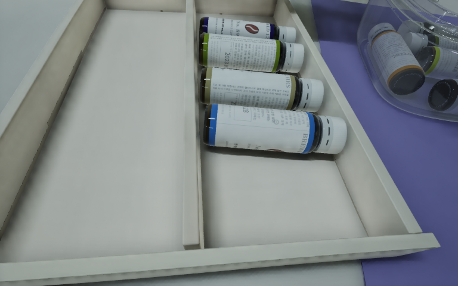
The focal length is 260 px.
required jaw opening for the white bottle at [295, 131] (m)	0.023
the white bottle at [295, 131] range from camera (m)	0.136
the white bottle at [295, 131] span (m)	0.063
